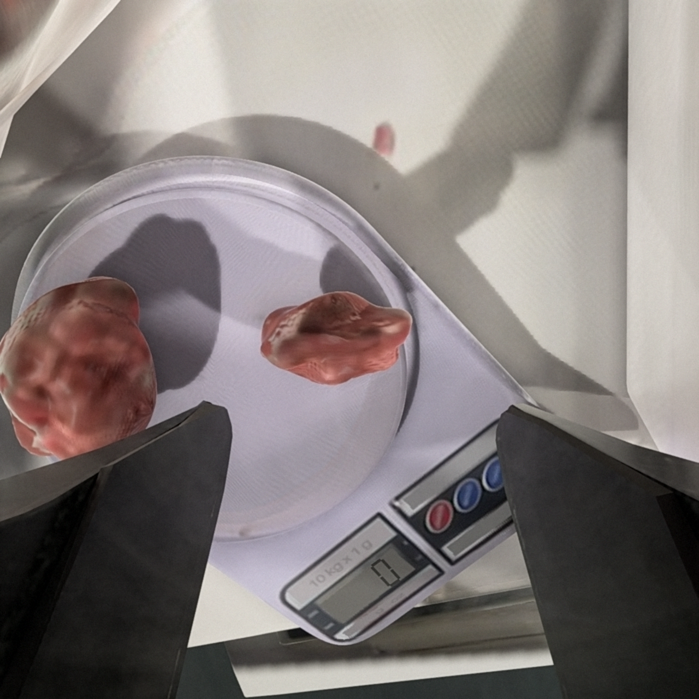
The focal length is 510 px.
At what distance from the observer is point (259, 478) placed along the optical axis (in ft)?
0.674

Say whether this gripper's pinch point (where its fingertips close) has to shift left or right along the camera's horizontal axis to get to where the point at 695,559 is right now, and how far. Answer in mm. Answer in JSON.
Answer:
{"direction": "right", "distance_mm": 33}

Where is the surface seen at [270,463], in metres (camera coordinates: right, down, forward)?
(-0.031, 0.046, 0.204)

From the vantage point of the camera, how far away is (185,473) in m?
0.089

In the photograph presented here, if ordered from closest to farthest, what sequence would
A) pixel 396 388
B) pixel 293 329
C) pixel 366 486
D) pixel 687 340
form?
1. pixel 293 329
2. pixel 687 340
3. pixel 396 388
4. pixel 366 486

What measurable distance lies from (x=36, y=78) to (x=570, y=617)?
0.148 m

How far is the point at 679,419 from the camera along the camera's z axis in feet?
0.577

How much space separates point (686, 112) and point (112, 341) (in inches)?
7.14

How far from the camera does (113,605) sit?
64 millimetres

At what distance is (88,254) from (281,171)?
2.85 inches

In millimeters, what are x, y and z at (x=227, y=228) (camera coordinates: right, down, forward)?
(-42, -42, 176)

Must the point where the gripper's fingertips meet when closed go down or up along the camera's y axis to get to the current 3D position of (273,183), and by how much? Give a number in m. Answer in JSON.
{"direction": "up", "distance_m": 0.069}

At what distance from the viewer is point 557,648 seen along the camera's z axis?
8.7 centimetres

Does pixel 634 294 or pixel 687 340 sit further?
pixel 634 294

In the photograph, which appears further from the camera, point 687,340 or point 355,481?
point 355,481

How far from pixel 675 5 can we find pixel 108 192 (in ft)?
0.616

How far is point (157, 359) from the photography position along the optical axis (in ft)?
0.618

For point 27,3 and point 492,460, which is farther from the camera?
point 492,460

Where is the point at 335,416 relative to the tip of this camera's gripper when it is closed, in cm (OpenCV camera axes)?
(-0.8, 1.5, 8.6)

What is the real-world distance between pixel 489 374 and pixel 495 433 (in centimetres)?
2.8

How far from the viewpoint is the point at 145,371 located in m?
0.160

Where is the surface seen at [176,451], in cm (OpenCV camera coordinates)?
(-2.8, 1.7, 8.4)

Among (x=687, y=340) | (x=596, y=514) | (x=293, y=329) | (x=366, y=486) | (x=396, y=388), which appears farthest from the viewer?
(x=366, y=486)

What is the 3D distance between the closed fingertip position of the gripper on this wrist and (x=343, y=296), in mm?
45

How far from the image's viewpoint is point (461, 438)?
0.220 meters

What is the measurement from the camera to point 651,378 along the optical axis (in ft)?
0.658

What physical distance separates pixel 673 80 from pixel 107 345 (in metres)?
0.189
